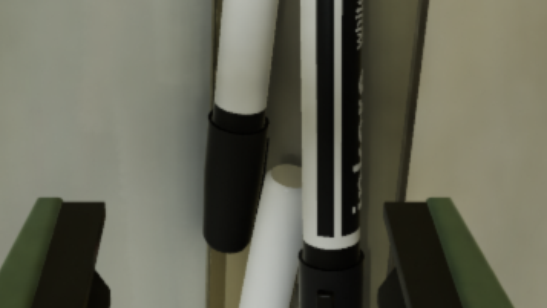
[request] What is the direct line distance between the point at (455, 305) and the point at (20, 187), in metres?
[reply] It's about 0.107 metres.
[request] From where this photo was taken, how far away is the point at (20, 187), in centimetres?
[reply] I'd say 22.7 centimetres.
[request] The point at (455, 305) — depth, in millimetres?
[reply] About 160 millimetres from the camera.
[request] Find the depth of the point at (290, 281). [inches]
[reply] 10.3 inches from the camera.
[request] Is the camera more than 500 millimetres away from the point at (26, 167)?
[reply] no
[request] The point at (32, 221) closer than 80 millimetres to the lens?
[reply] no
